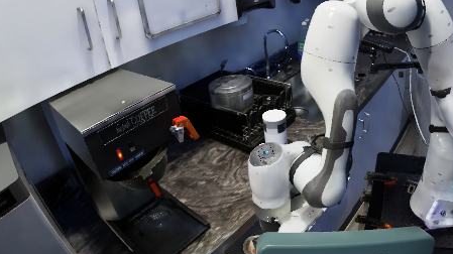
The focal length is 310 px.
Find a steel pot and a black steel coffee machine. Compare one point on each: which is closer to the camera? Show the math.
Steel pot: at (228, 92), depth ≈ 109.5 cm
Black steel coffee machine: at (108, 128), depth ≈ 53.1 cm
Depths: 53.1 < 109.5
Closer: black steel coffee machine
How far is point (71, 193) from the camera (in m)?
1.038
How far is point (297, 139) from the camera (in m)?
1.169
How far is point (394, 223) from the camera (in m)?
0.787
